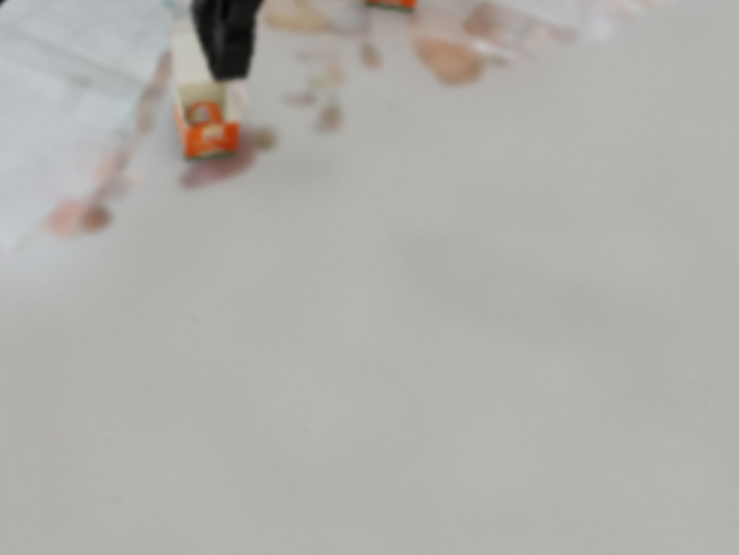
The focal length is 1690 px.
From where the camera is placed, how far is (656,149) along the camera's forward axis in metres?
1.599

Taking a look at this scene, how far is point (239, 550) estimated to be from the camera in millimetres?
1316

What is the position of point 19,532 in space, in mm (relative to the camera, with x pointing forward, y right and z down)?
(1302, -272, 198)

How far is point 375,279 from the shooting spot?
1476mm

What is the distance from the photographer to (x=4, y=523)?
130.4cm

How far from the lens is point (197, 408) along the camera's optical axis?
1382 mm

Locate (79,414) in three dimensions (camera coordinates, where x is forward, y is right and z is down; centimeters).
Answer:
(136.5, -23.5, 11.2)

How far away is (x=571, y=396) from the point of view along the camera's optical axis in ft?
4.705

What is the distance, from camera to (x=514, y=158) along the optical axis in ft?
5.155

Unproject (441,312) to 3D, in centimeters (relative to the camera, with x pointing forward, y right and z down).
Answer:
(146.6, 6.3, 3.0)

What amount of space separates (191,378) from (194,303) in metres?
0.075

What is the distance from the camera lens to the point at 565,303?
4.879ft

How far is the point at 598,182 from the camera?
1.568 m
